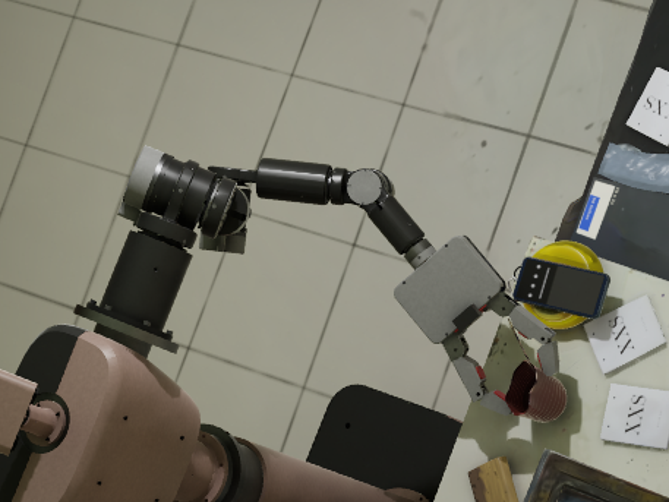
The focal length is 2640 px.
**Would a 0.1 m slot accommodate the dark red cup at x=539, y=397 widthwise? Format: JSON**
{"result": true}

